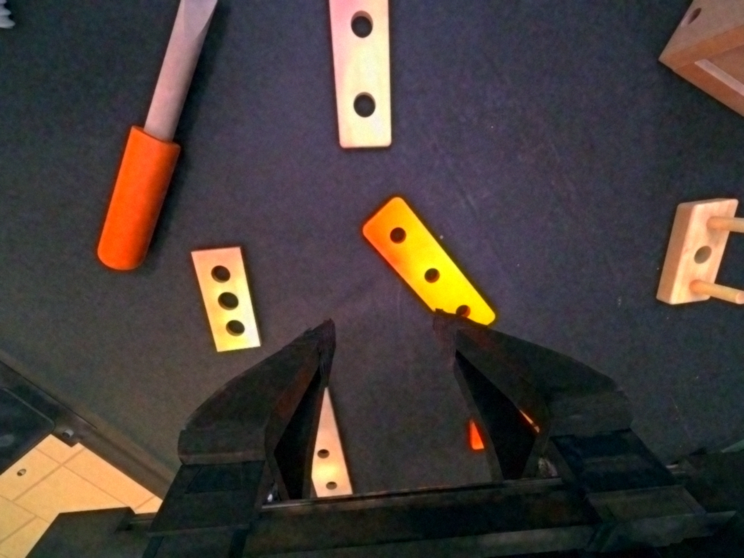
left-right and up-down from the gripper axis to the long pale board seen at (x=372, y=63) (centimeters; count right and down as positive)	0, -11
sideways move to the screwdriver seen at (x=148, y=168) (centimeters; positive means right)	-12
the short wooden board seen at (x=246, y=306) lateral displacement relative to the gripper (centimeters; count right as positive)	-9
L/R of the yellow-orange board seen at (x=453, y=289) w.r.t. gripper	right
end-effector offset to point (x=530, y=101) (centimeters; use signs: + is right and down and forward)	9, -10, 8
gripper advance to level with the short wooden board seen at (x=246, y=306) (centimeters)	5
vertical aim offset for the screwdriver seen at (x=148, y=168), gripper frame (centimeters; use signs: + is down)	-7
